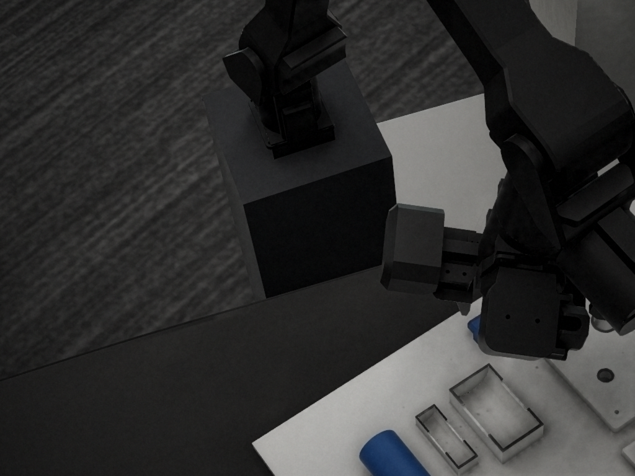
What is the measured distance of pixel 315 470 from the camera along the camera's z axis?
1.009m

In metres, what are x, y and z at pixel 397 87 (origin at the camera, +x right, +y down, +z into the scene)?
(0.135, -0.253, 2.243)

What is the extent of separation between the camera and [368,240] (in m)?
1.279

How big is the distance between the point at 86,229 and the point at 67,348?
22.2 cm

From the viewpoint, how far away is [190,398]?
1.065 meters

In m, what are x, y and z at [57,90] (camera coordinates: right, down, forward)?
(-0.450, -0.256, 2.322)

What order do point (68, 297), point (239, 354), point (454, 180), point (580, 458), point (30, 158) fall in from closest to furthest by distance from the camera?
point (580, 458), point (239, 354), point (454, 180), point (68, 297), point (30, 158)

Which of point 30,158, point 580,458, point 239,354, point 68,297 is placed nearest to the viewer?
point 580,458

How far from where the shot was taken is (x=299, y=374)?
106.7 cm

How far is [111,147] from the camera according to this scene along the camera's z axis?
2231 millimetres

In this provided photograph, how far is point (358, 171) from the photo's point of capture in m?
1.194

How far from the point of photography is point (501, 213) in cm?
87.5

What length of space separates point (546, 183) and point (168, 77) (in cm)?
159.6

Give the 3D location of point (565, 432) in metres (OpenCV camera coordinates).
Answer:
(0.186, 0.146, 1.006)

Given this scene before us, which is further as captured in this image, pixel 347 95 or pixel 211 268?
pixel 211 268

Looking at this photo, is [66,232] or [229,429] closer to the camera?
[229,429]

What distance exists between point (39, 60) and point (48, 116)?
140 millimetres

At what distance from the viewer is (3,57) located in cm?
238.4

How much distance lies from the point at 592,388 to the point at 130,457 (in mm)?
359

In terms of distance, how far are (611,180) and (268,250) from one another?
1.582 ft

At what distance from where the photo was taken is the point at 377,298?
3.616ft

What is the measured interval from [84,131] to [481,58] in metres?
1.541

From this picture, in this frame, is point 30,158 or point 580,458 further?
point 30,158
